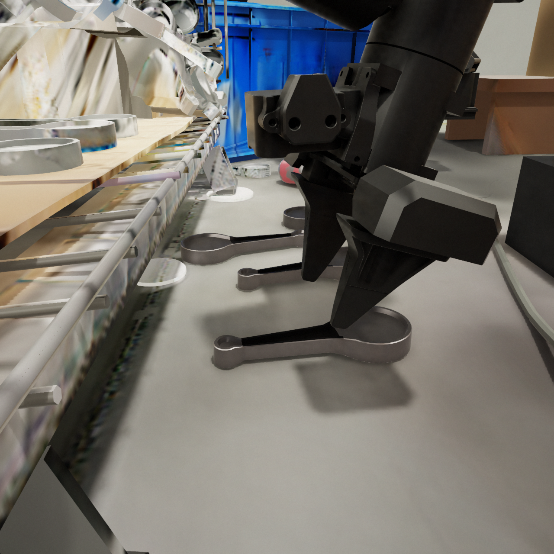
Prompt: Which sits in front relative to the camera, the grey hose at (514, 283) or the spoon-shaped metal rod at (391, 341)? Answer in a sentence.
Response: The nearer one is the spoon-shaped metal rod.

Prompt: Is distance camera to the point at (97, 246) smaller than 10 centimeters?
Response: no

Prompt: From where this photo was taken, how far away is the point at (46, 214)? Answer in a sentence.
Response: The point at (46, 214) sits about 18.6 centimeters away.

Prompt: Determine whether the point at (124, 282) is positioned at a distance of less than 55 centimeters from the camera.
Response: yes

Prompt: If I'm looking through this camera, how far away is the point at (246, 245)? Tell me briefly.
Response: 49.3 centimeters from the camera.

Prompt: If you stretched a string from the spoon-shaped metal rod at (391, 341) straight to the point at (246, 245), how long would it be? Answer in a sentence.
Response: That's roughly 22.8 centimeters.

Prompt: What is the Euclidean distance between the point at (78, 45) and the grey hose at (514, 283)? Tell me briefly.
Response: roughly 52.1 centimeters

Prompt: Can you see whether the point at (78, 45) or the point at (114, 202) is farther from the camera? Tell me briefly.
Response: The point at (78, 45).

